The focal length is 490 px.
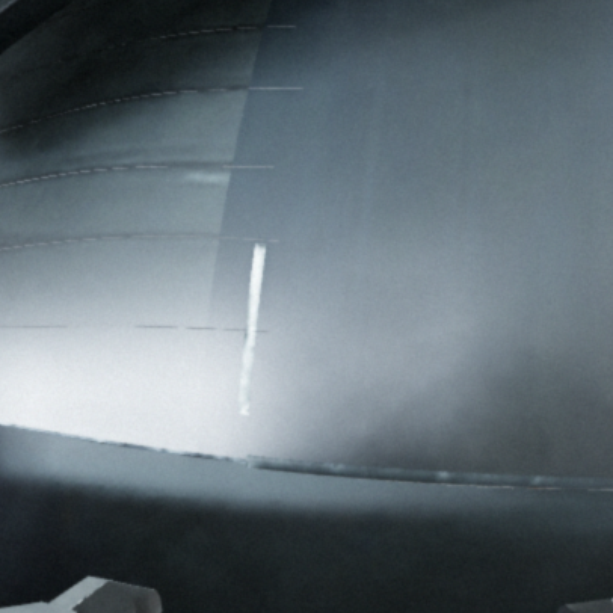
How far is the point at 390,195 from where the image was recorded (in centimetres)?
8.2

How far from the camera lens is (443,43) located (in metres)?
0.085

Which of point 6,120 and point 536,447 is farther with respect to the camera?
point 6,120

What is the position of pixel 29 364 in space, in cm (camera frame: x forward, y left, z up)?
(8.7, 5.6, -1.0)

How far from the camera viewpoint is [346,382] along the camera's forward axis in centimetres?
7.9

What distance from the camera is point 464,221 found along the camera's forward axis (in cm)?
8.0

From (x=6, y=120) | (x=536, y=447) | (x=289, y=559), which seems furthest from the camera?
(x=289, y=559)

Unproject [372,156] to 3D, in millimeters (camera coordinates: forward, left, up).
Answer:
(84, -11, 27)

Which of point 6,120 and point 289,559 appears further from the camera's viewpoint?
point 289,559

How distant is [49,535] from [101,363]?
0.229m

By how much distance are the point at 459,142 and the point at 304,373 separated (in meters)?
0.049

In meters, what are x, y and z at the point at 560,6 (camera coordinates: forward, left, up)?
(0.084, -0.052, 0.069)

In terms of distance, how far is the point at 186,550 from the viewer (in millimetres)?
229

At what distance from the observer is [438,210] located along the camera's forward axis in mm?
81

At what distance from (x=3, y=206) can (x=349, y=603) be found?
228 mm

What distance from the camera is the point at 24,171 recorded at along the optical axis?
0.094m

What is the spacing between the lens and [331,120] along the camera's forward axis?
0.281ft

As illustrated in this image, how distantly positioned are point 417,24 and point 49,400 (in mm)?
103

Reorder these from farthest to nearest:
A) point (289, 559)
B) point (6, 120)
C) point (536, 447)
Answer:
point (289, 559), point (6, 120), point (536, 447)

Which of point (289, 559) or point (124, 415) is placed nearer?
point (124, 415)

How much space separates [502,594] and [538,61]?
0.238 m

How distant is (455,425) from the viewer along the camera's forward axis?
0.075m
